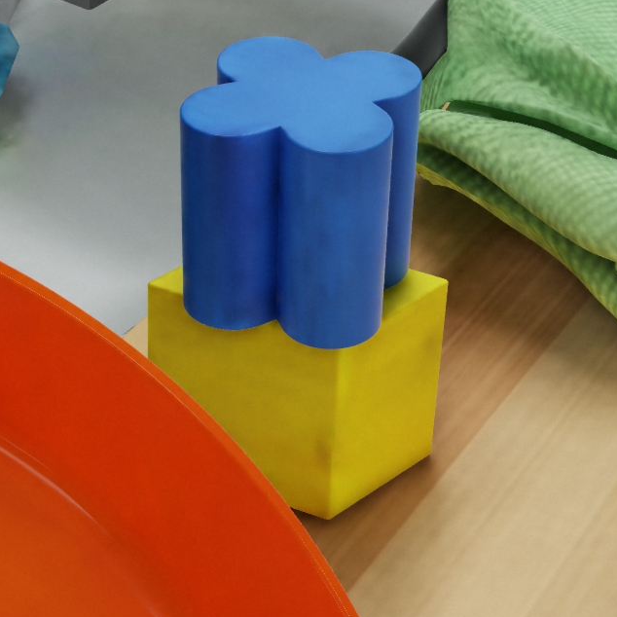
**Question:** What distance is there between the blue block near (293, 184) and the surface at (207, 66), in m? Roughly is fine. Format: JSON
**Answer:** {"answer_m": 1.34}

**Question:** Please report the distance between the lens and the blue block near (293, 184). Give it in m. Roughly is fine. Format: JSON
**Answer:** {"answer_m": 0.33}

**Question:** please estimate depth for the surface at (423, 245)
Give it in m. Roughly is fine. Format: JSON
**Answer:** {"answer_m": 0.45}

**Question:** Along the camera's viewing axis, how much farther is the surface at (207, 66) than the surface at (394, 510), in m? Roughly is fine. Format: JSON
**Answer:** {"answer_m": 1.28}

